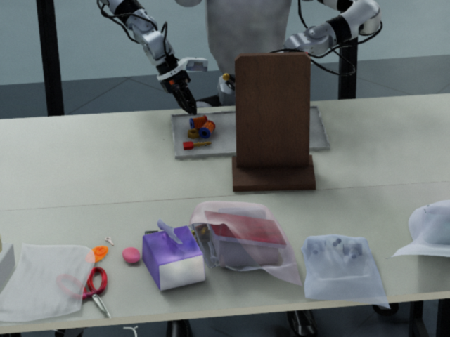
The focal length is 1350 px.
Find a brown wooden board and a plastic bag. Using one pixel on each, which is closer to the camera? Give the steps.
Brown wooden board: pixel (273, 90), depth ≈ 293.7 cm
Plastic bag: pixel (43, 295), depth ≈ 265.7 cm
Compare the depths: 265.7 < 293.7
Answer: plastic bag
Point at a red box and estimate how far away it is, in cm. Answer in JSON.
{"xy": [226, 244], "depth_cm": 270.2}
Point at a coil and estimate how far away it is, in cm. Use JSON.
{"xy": [200, 121], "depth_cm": 320.0}
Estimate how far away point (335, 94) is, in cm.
494.8
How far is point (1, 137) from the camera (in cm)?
320.7
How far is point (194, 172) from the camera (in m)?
3.059
